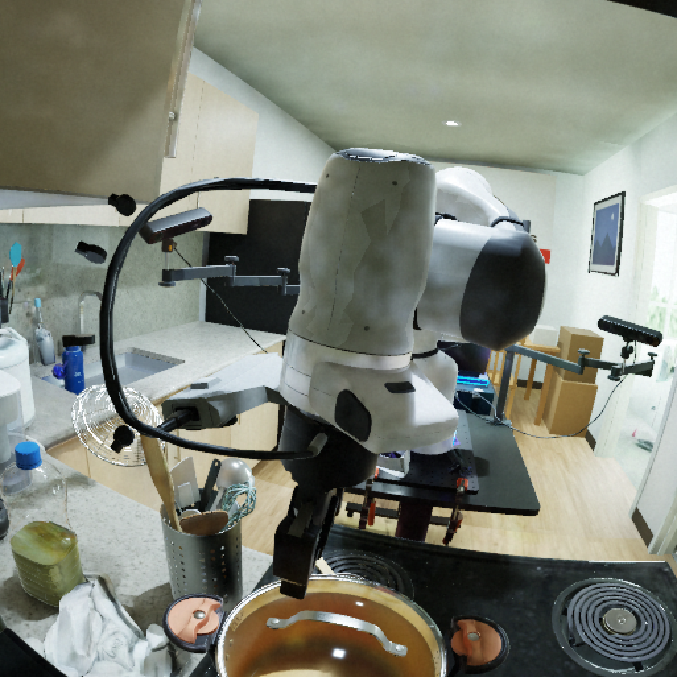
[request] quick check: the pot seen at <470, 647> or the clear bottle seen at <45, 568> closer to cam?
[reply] The nearer one is the pot.
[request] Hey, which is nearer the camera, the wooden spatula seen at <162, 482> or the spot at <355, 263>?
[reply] That would be the spot at <355, 263>.
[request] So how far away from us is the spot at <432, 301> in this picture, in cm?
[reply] 31.1 cm from the camera.
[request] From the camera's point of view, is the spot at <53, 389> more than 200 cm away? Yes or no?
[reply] no
